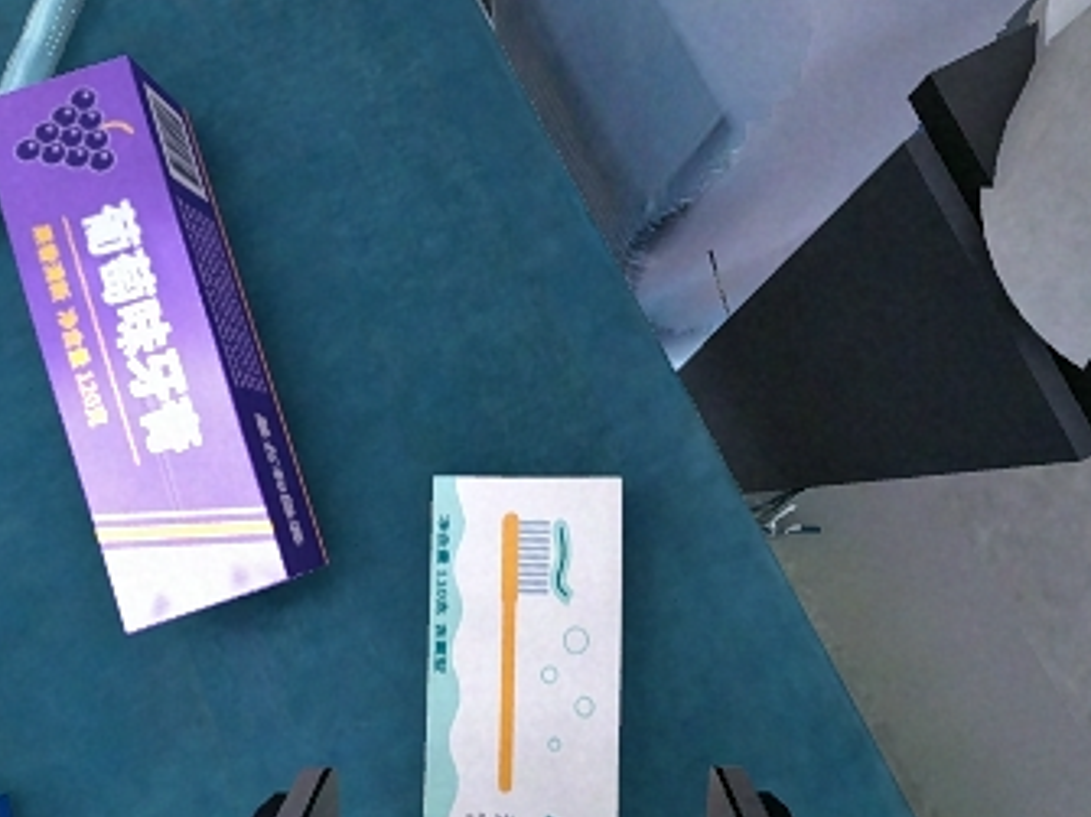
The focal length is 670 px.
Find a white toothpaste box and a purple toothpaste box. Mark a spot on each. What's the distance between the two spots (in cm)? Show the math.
White toothpaste box: pixel (555, 769), depth ~ 20.1 cm
Purple toothpaste box: pixel (200, 388), depth ~ 21.6 cm
Offset in the image plane ~ 16.2 cm
Depth offset = 21.6 - 20.1 = 1.5 cm
Straight-line distance = sqrt(offset in the image plane**2 + depth offset**2) = sqrt(16.2**2 + 1.5**2) = 16.3 cm
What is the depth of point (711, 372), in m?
0.586
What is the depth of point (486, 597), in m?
0.204
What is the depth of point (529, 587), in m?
0.204
